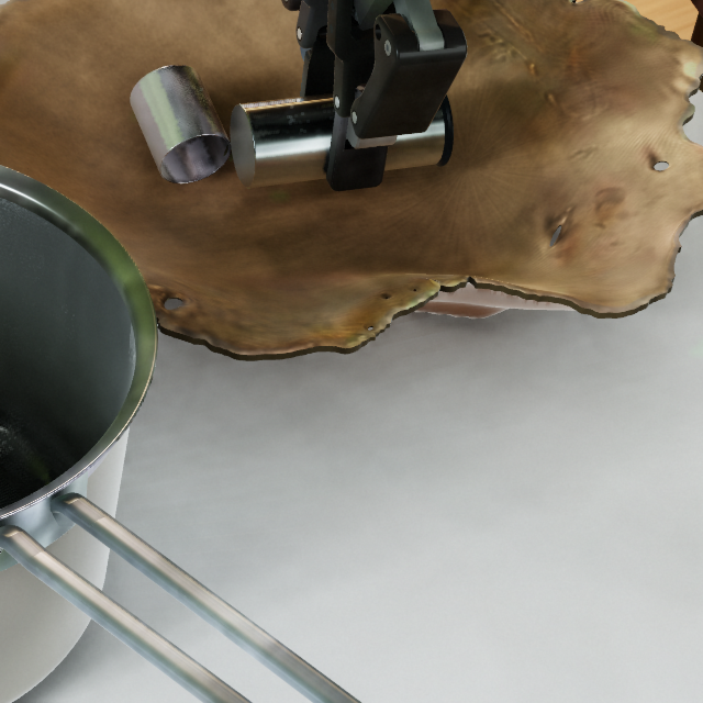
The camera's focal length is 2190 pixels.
1. What depth does the camera see point x=188, y=669 at, in mm?
The z-distance from the camera to point x=188, y=669 is 553 mm.
2. Depth estimate for the short metal cylinder located at x=182, y=140, please. (in mm)
Measured from the camera, the short metal cylinder located at x=182, y=140 is 845 mm away.
3. How far away does point x=408, y=288 sit from the point where this was shot, in mm?
The depth of point x=408, y=288 is 777 mm.
4. How far into the scene is point x=605, y=570, counting from the camera, in mm?
The image puts point x=605, y=570 at a depth of 754 mm.
5. Tell me how far it is between the short metal cylinder located at x=182, y=140 and point x=605, y=570. (in mm)
The 3D distance between the short metal cylinder located at x=182, y=140 and point x=605, y=570 comes to 237 mm.
6. Measure point x=208, y=100 to point x=621, y=137, straight line. (in mm)
From point x=208, y=100 to point x=621, y=137 it is 164 mm.
7. Who's closer to the camera, point x=621, y=137 or point x=620, y=587?
Depth-wise, of point x=621, y=137 and point x=620, y=587, the nearer is point x=620, y=587.
